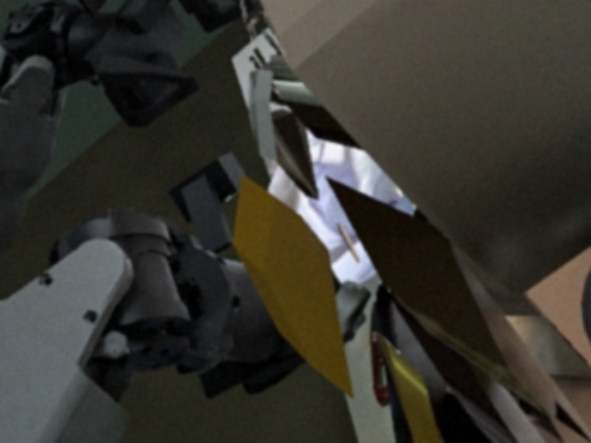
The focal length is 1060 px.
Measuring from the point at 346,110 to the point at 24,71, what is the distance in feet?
2.110

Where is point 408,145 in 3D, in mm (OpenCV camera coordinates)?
(36, -25, 351)

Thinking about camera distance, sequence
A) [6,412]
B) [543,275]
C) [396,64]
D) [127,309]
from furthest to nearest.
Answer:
[127,309] > [6,412] > [543,275] > [396,64]

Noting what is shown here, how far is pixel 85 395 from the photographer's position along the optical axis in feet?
1.577

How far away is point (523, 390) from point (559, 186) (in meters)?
0.074

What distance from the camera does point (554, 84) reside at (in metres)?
0.349

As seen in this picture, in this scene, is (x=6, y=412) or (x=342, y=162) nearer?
(x=6, y=412)

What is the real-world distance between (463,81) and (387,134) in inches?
1.12

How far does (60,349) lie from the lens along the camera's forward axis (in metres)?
0.483

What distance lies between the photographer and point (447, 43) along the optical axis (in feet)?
1.102

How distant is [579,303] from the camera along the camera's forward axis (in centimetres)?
39.4

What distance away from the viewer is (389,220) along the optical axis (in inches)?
15.07

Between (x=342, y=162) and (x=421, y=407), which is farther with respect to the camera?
(x=342, y=162)

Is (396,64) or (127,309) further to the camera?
(127,309)

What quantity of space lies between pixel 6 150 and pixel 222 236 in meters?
0.429

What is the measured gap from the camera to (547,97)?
351 mm

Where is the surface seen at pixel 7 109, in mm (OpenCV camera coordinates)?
(-264, -104, 955)

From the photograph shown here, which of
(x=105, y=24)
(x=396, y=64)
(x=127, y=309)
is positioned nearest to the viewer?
(x=396, y=64)

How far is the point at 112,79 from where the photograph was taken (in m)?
0.820

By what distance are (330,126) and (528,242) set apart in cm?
10.9

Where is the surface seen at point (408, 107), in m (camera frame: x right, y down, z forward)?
(0.035, -0.036, 0.344)

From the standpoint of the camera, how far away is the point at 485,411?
0.371 m

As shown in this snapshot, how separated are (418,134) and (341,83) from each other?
3.2 centimetres
